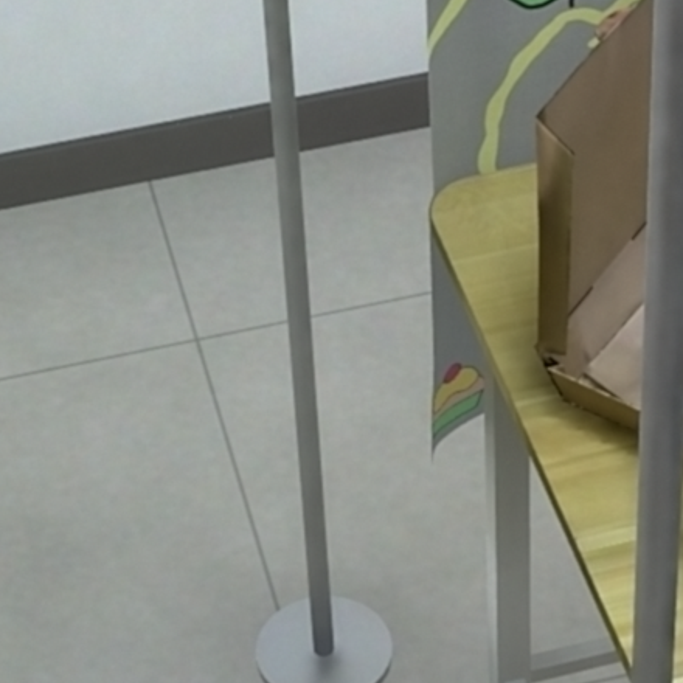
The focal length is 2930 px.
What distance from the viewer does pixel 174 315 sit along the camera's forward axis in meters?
3.393

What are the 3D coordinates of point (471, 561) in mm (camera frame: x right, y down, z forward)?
(137, 232, 3106)

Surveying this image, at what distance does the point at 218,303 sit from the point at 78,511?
350mm

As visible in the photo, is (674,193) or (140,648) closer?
(674,193)

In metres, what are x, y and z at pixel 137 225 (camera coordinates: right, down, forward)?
(-0.245, -0.139, 3.508)

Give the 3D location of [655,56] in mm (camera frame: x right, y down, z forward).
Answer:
(136, -123, 1262)

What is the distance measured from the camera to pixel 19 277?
3.452 metres

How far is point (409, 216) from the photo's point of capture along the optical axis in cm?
349.8

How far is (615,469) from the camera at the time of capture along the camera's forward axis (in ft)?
7.161

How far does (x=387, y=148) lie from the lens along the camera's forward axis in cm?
359.0

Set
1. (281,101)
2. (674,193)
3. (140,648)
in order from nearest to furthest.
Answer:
(674,193) → (281,101) → (140,648)

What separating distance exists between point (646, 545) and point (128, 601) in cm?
166.2

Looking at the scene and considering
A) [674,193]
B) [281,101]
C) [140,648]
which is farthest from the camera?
[140,648]

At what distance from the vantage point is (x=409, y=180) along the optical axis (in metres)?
3.545

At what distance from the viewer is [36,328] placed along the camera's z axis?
3.389 metres

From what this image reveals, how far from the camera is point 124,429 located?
326.7 centimetres

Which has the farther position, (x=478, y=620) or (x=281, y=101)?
(x=478, y=620)

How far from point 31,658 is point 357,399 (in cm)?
49.4

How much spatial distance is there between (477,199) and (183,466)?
0.902 metres

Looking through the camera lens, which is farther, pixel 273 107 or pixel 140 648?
pixel 140 648

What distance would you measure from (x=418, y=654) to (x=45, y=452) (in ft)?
1.659

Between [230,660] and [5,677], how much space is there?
0.760 ft

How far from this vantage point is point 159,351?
335.2 centimetres
